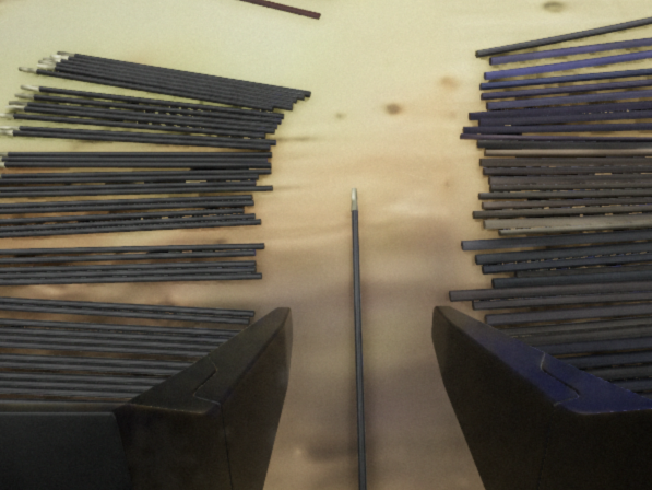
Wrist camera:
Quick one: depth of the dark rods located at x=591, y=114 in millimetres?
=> 166
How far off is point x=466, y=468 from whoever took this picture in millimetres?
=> 130
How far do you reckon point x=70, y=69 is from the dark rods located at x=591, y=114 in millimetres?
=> 244
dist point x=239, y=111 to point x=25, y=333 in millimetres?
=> 127
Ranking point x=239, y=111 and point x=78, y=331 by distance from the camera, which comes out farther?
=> point x=239, y=111
